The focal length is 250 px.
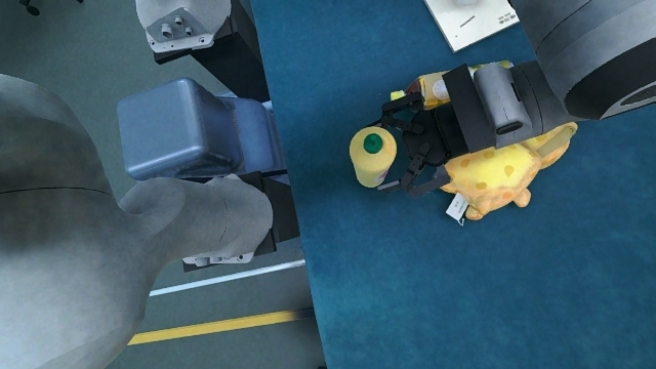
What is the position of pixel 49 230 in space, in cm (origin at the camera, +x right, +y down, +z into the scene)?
(-18.3, 3.0, 16.4)

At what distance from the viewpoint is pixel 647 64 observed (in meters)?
0.16

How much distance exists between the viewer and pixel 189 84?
1.858 feet

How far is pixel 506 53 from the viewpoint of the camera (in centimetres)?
48.0

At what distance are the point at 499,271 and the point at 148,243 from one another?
52.2 centimetres

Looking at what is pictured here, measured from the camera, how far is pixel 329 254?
0.49 metres

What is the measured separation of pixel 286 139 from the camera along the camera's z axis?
53.4 cm

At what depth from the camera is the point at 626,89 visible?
17.8cm

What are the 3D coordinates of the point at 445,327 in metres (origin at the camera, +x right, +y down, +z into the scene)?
(0.209, 0.255, 0.443)

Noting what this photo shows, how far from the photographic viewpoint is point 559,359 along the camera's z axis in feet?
1.35

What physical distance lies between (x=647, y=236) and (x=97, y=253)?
2.394 ft

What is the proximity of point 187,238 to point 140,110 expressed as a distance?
446 millimetres

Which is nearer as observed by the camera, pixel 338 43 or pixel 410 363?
pixel 410 363

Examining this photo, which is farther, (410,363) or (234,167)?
(234,167)

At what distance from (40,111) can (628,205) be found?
0.75m

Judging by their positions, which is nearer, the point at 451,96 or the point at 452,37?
the point at 451,96

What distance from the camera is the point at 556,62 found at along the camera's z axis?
7.95 inches

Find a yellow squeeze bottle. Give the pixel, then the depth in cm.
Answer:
[372,167], 30.4 cm
